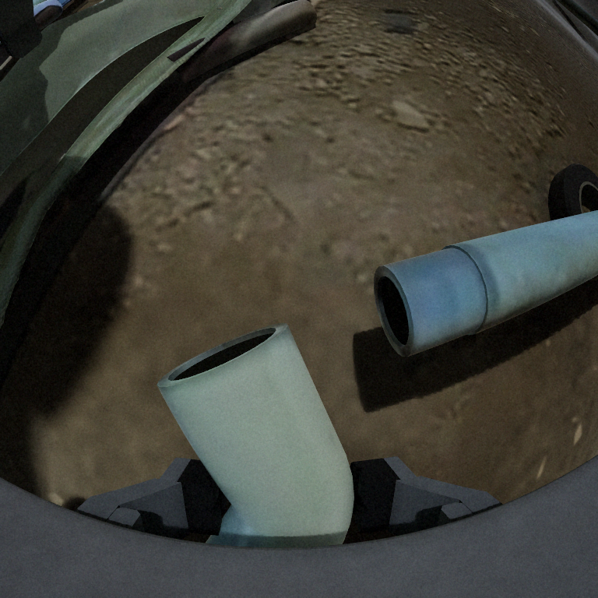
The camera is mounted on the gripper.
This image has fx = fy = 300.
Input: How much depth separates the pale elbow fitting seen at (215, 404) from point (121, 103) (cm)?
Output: 5.1 cm
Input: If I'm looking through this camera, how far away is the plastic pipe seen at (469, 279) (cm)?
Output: 7.0 cm
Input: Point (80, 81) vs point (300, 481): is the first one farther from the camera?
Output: Yes
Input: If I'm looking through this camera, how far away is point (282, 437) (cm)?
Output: 5.5 cm
